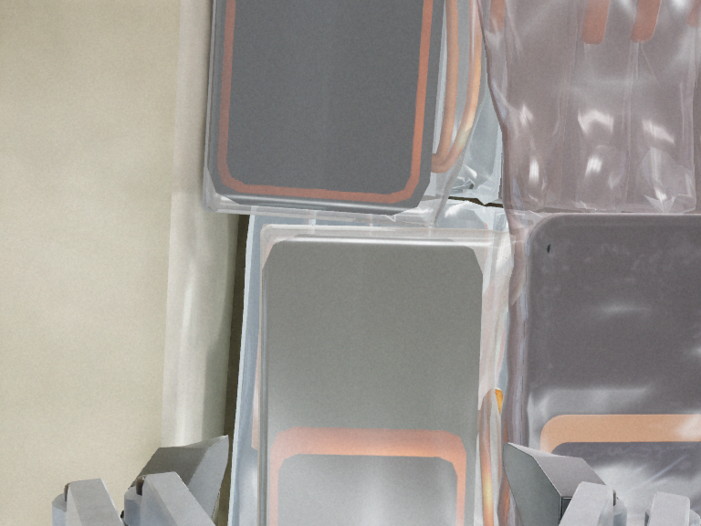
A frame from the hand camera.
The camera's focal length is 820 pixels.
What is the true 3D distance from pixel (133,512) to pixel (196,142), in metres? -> 0.113 metres
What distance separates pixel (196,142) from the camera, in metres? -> 0.236 metres
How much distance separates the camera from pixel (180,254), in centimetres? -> 22.4 centimetres
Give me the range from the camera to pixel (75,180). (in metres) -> 0.201 metres
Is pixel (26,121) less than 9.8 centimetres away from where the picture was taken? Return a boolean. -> false
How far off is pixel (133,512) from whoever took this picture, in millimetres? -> 158 millimetres
